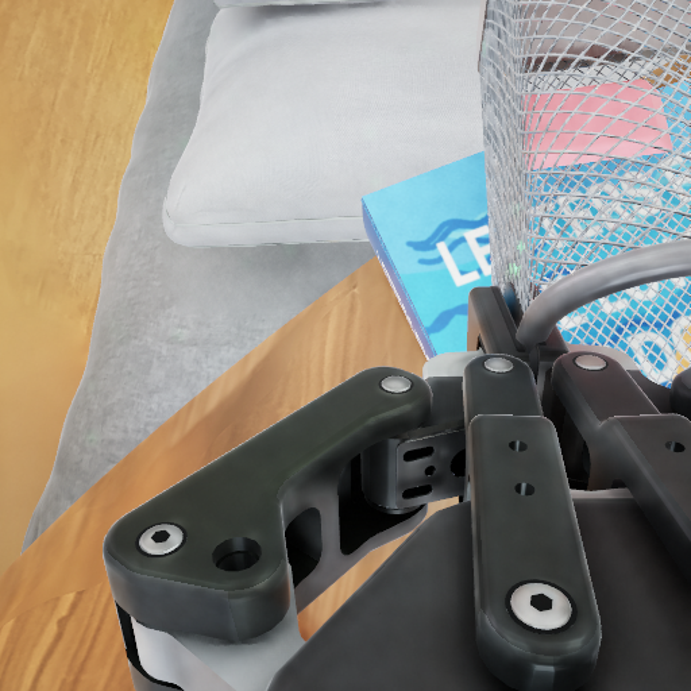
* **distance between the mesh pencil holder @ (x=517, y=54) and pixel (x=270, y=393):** 168 mm
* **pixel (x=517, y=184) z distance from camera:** 154 mm
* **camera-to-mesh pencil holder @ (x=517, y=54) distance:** 153 mm
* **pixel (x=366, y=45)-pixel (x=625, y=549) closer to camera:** pixel (x=625, y=549)
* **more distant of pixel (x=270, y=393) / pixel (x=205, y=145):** pixel (x=205, y=145)
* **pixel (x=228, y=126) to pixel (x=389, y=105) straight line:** 161 mm
